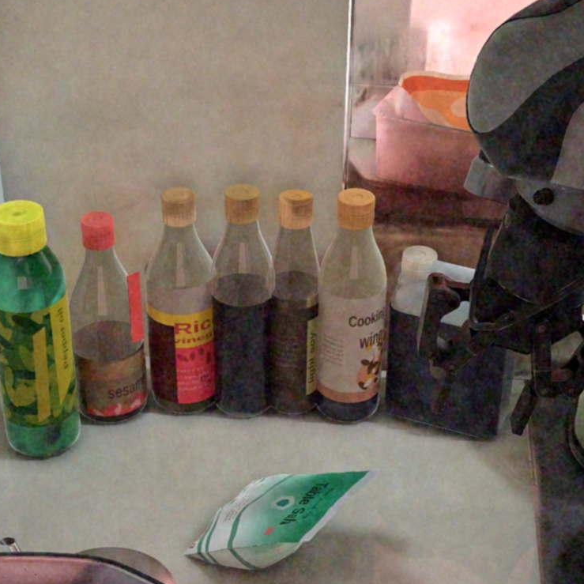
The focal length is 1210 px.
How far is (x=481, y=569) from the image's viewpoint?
41.30 inches

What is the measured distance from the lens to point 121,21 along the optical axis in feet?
3.650

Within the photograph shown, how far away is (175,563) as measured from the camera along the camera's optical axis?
1.051 metres

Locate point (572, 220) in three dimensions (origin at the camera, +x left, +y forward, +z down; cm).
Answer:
(-18.2, 78.2, -4.6)

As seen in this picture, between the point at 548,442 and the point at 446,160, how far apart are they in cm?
30.0

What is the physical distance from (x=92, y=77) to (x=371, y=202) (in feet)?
0.955

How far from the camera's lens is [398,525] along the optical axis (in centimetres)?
109.4

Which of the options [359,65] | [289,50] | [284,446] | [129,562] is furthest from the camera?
[359,65]

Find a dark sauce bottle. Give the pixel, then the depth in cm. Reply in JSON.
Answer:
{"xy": [246, 255], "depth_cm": 112.9}

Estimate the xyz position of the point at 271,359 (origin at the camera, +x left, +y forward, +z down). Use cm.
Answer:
(2.0, 119.9, 6.7)

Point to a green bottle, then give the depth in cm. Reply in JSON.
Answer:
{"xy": [41, 314], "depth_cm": 108.0}

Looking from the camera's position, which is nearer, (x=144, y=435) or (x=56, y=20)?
(x=56, y=20)

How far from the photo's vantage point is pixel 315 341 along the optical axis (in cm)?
118.9

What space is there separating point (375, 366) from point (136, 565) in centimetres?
41.8

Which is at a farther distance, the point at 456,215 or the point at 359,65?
the point at 359,65

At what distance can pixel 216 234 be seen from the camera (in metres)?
1.222

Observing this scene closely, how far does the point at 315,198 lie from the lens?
1189mm

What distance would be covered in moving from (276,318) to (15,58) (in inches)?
13.74

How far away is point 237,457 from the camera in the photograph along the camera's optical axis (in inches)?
46.14
